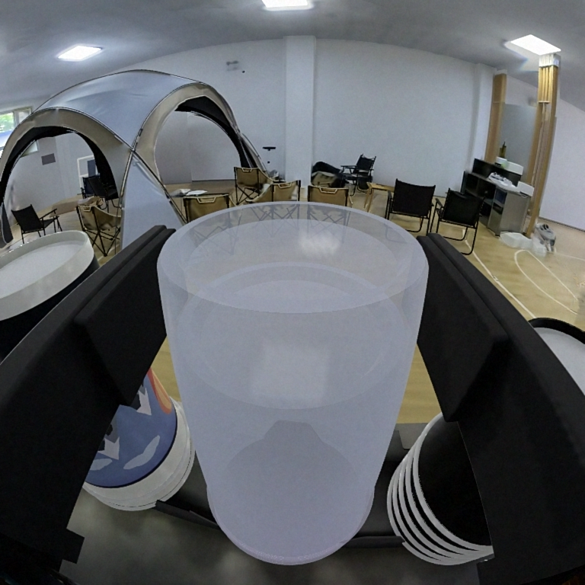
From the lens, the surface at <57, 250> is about 10.0 cm away.
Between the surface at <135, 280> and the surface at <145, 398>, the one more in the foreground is the surface at <135, 280>.
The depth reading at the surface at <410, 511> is 11.1 cm.
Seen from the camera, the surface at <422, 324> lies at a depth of 6.5 cm.
